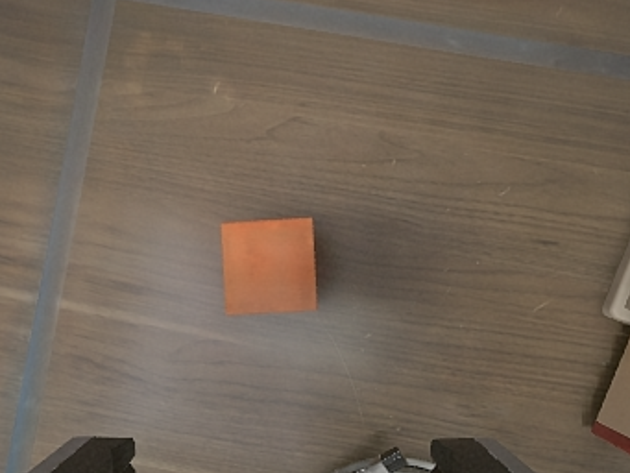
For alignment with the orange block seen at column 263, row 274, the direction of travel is left.
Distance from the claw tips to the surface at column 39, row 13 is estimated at 0.339 m.
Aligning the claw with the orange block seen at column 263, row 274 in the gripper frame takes 0.013 m left and 0.048 m up.
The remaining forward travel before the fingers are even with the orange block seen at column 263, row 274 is 0.097 m.
